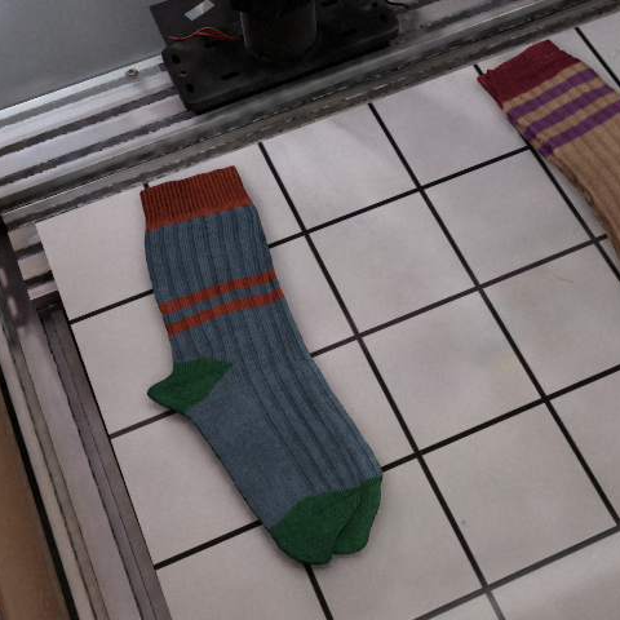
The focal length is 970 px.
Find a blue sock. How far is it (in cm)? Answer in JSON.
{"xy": [304, 472], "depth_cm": 65.7}
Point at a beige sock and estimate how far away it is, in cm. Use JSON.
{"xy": [549, 153], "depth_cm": 78.3}
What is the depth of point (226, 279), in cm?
73.1
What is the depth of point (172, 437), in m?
0.684
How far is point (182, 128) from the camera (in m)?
0.818
